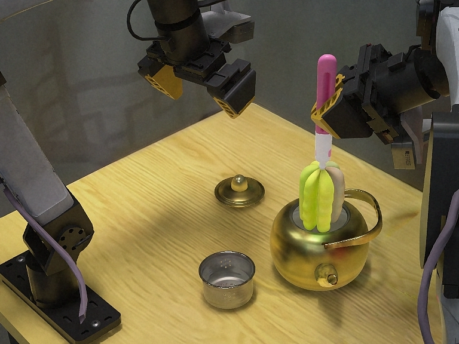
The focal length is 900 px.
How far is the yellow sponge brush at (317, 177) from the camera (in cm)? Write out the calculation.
Actual size ≈ 5.3 cm
Edges: (300, 177), (344, 177)
Apparent size = 344 − 300 = 44 px
Depth = focal length × actual size / apparent size = 900 × 5.3 / 44 = 108.4 cm
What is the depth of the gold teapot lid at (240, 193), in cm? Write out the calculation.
Actual size ≈ 5.0 cm
Edges: (234, 176), (245, 207)
Apparent size = √((245 − 234)² + (207 − 176)²) = 33 px
Depth = focal length × actual size / apparent size = 900 × 5.0 / 33 = 136.4 cm
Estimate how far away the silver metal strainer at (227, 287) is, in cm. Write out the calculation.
Actual size ≈ 7.9 cm
Edges: (227, 250), (227, 308)
Apparent size = 308 − 250 = 58 px
Depth = focal length × actual size / apparent size = 900 × 7.9 / 58 = 122.6 cm
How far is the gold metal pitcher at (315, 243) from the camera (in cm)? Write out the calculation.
Actual size ≈ 14.5 cm
Edges: (270, 252), (380, 231)
Apparent size = √((380 − 270)² + (252 − 231)²) = 112 px
Depth = focal length × actual size / apparent size = 900 × 14.5 / 112 = 116.5 cm
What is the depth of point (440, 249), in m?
0.67
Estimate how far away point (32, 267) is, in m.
1.12
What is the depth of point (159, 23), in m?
1.07
